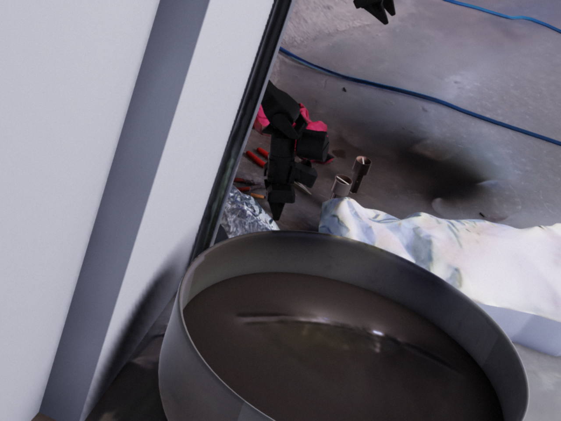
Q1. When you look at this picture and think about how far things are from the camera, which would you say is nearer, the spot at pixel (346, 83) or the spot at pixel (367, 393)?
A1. the spot at pixel (367, 393)

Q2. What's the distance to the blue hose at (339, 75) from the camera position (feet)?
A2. 16.3 ft

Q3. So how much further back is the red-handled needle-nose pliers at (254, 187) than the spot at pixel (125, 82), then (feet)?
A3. 4.5 ft

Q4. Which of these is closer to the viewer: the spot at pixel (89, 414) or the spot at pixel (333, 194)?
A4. the spot at pixel (89, 414)

